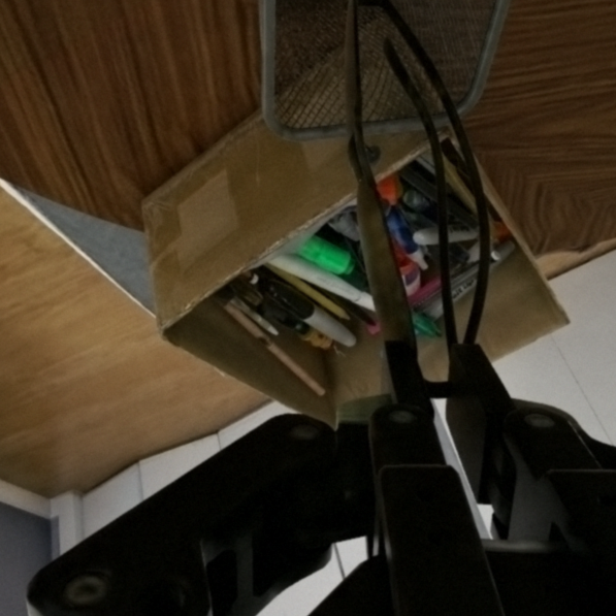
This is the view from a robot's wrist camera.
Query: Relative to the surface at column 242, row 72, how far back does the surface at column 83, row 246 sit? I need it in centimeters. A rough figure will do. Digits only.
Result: 79
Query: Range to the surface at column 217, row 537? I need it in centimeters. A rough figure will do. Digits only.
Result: 10
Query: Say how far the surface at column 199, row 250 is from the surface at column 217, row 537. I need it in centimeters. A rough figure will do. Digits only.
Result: 31
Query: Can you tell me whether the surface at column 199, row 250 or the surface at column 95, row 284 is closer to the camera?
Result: surface at column 199, row 250
